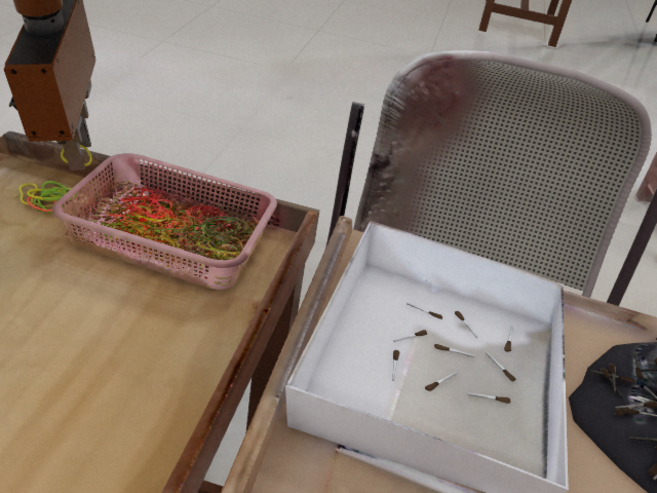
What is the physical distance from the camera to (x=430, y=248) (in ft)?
2.67

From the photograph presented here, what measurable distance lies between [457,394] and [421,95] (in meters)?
0.54

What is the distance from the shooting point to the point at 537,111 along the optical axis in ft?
3.43

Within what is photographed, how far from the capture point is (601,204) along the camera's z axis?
3.588 ft

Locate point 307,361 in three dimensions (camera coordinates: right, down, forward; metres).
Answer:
(-0.020, 0.109, 0.654)

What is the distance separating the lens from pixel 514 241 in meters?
1.15

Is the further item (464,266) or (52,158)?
(52,158)

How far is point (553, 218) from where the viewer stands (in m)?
1.13

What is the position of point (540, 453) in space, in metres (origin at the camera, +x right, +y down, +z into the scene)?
(0.202, 0.197, 0.655)

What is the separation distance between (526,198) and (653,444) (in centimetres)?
53.5

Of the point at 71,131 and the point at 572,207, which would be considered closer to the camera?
the point at 71,131

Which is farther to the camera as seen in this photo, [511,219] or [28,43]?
[511,219]

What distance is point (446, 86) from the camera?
105.2 centimetres

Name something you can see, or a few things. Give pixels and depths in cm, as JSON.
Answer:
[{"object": "pink plastic basket", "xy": [123, 161], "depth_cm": 89.3}, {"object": "white box", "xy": [372, 302], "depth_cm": 79.7}]

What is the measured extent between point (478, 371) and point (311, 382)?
0.18 metres

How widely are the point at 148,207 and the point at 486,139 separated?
21.64 inches

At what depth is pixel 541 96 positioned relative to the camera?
101.3 cm

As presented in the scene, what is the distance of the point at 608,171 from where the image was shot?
107.0cm
